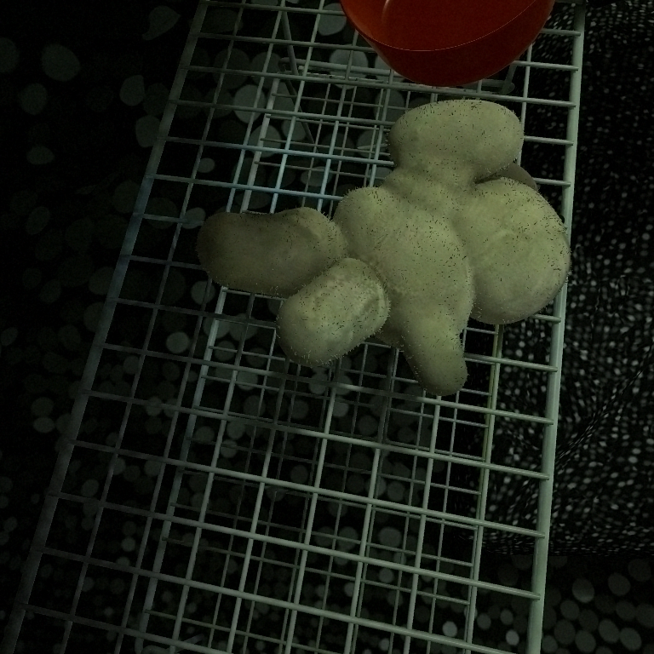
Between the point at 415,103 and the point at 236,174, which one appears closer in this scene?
the point at 236,174

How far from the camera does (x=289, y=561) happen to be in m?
0.589

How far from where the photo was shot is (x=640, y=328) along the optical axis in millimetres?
493

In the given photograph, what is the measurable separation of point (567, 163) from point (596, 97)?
9.83 inches

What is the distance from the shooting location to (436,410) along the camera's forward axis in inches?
11.75

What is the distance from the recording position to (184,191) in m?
0.745

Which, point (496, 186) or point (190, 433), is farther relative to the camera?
point (190, 433)

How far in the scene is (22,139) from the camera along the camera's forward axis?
0.792 m

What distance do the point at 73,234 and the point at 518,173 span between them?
0.551 metres

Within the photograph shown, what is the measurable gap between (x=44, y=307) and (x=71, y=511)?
239 mm

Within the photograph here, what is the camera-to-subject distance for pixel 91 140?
0.794 m

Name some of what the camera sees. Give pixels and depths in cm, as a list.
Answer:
- white wire shelf rack [431,519]: 46.3 cm
- cream plush toy [415,256]: 26.0 cm

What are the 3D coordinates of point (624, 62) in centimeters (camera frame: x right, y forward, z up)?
(26.9, 53.1, 23.9)

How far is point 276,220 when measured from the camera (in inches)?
10.50

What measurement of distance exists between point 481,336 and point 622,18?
0.328 m

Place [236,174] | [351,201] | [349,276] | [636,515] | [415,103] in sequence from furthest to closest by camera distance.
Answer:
[415,103] > [636,515] > [236,174] > [351,201] > [349,276]

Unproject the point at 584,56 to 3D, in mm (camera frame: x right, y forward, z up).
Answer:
(239, 545, 251)

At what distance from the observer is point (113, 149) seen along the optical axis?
779 mm
